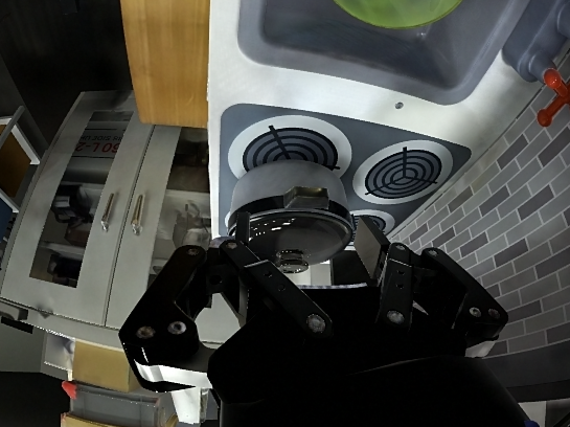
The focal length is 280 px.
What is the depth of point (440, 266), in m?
0.107
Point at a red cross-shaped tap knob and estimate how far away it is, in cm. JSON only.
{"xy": [544, 118], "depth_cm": 10.2}
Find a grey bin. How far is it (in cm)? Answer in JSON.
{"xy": [101, 409], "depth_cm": 57.6}
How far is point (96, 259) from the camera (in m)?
0.771
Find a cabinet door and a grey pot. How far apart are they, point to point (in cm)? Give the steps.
Cabinet door: pixel (91, 151), depth ≈ 96.1 cm
Grey pot: pixel (275, 184), depth ≈ 23.6 cm
Difference in the image plane ≈ 68.2 cm
Depth difference = 96.1 − 23.6 = 72.5 cm
Total distance = √(difference in the image plane² + depth difference²) = √(68.2² + 72.5²) = 99.5 cm
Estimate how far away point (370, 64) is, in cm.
16.1
